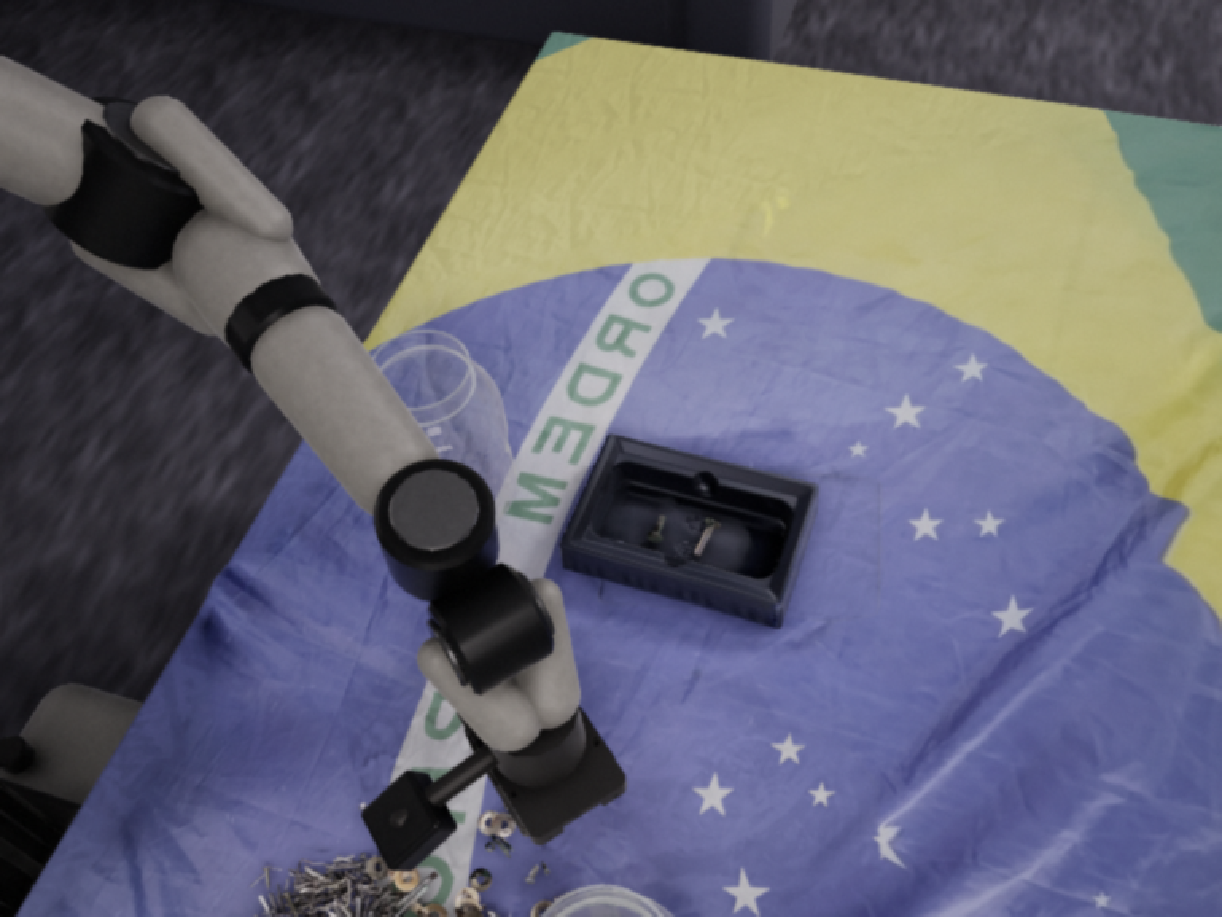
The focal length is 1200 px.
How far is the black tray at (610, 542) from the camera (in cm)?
91.4
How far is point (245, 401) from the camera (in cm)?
202.1
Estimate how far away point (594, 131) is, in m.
1.231
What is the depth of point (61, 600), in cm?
181.4
